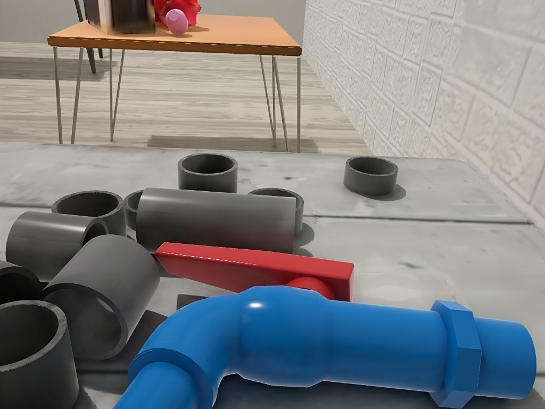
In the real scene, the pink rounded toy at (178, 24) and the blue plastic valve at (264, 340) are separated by 27 inches, point to point.
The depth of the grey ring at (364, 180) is 9 inches.
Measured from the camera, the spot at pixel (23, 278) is 5 inches away.
